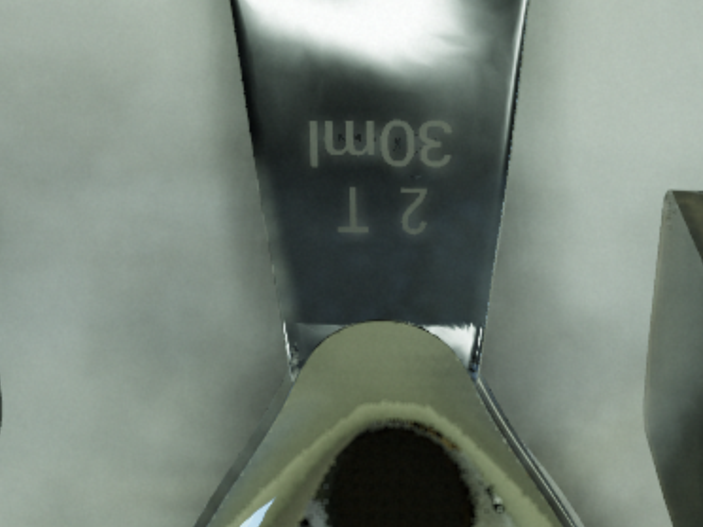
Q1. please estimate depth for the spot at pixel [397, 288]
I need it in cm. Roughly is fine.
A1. 13 cm.

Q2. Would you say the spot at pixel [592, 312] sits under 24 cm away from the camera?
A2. Yep.

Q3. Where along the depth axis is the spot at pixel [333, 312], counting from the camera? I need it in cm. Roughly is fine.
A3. 13 cm.

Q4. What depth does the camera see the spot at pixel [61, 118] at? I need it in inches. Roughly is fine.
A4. 5 in.

